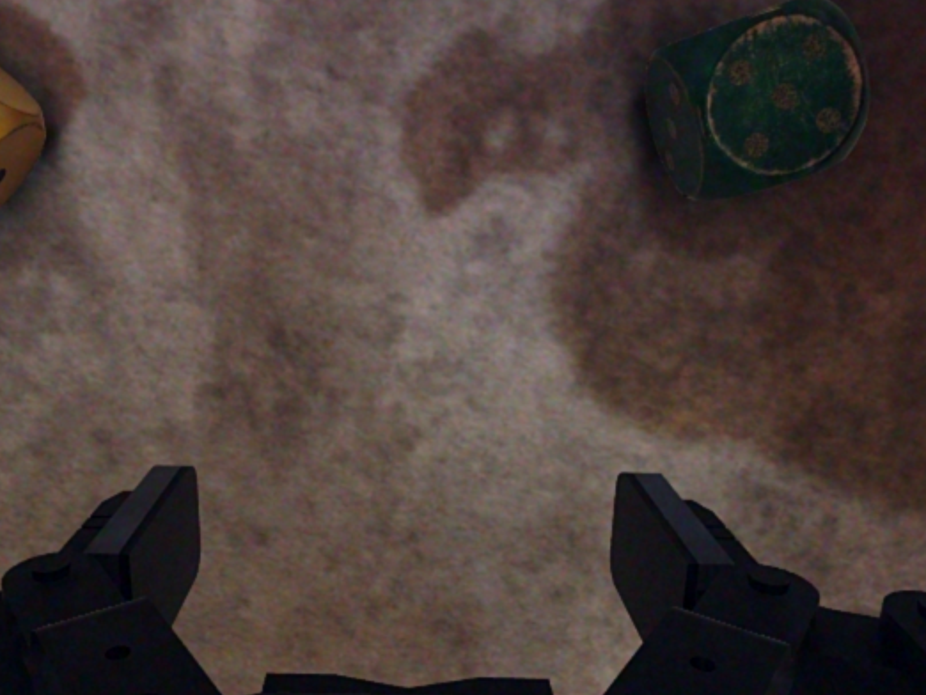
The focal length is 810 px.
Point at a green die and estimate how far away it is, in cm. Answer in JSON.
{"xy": [793, 96], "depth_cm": 23.2}
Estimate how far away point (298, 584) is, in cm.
33.0
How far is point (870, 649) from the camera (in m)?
0.100
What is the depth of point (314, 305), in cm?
30.1
